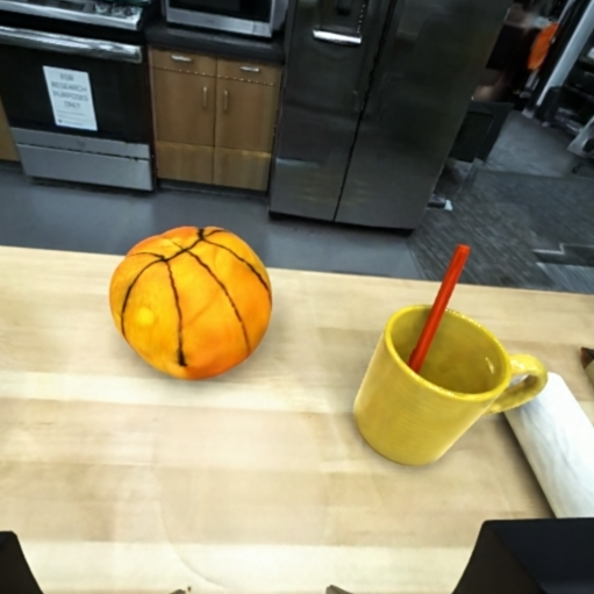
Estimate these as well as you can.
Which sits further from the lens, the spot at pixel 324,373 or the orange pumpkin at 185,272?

My answer is the spot at pixel 324,373.

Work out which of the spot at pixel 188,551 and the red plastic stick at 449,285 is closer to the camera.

Going with the spot at pixel 188,551.

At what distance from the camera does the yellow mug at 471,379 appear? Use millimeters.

316 mm.

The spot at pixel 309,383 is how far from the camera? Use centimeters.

About 36.4 cm from the camera.

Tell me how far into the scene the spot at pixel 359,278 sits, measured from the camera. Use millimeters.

The camera is 499 mm from the spot at pixel 359,278.

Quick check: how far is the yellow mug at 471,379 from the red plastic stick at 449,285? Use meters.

Around 0.081 m, point to point.

